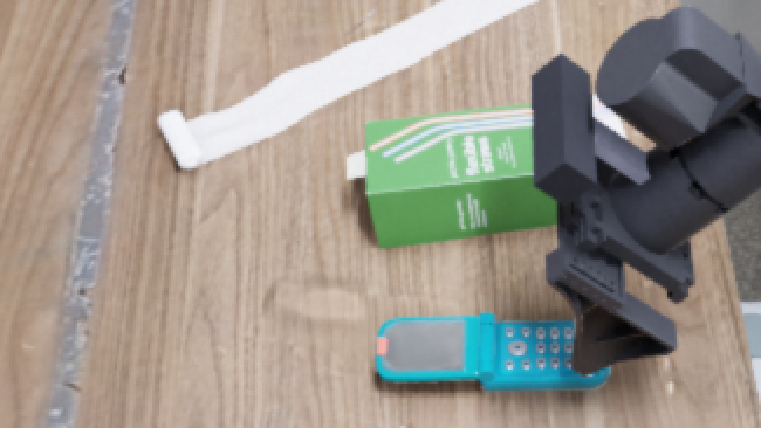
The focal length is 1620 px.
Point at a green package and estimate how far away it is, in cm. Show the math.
Pixel: (432, 195)
Endpoints: (440, 112), (458, 238)
Span in pixels = √((458 − 440)² + (238 − 112)²) = 127 px
Real span ≈ 9.4 cm
Depth = focal length × real span / span in pixels = 1620 × 9.4 / 127 = 119.9 cm
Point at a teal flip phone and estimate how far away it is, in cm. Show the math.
Pixel: (403, 351)
Endpoints: (492, 313), (492, 390)
Span in pixels = 390 − 313 = 77 px
Real span ≈ 5.3 cm
Depth = focal length × real span / span in pixels = 1620 × 5.3 / 77 = 111.5 cm
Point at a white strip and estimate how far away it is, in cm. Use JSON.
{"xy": [296, 90], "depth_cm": 128.7}
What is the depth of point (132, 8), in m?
1.363
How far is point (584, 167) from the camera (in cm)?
89.1
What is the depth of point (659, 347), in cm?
97.3
